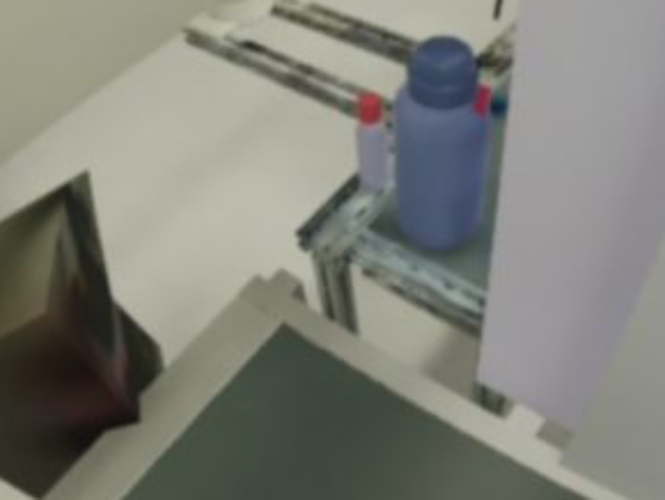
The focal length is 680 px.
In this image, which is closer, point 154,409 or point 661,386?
point 661,386

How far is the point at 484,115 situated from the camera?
0.572 metres

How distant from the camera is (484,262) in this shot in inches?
26.62

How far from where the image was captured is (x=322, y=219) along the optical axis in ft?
2.435

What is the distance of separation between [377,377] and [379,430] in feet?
0.173

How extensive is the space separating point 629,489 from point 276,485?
0.292 m

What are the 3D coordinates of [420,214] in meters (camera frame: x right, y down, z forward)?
(0.086, -0.035, 0.653)

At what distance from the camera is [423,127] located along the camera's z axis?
567 millimetres

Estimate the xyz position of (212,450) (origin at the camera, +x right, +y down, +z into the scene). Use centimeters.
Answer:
(-11.0, 17.8, 58.0)

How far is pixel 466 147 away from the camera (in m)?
0.579

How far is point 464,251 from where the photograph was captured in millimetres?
688

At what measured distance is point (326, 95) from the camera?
0.883m

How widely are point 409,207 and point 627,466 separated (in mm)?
321

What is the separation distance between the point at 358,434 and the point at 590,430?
20.4 centimetres

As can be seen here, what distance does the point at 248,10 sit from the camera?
978mm
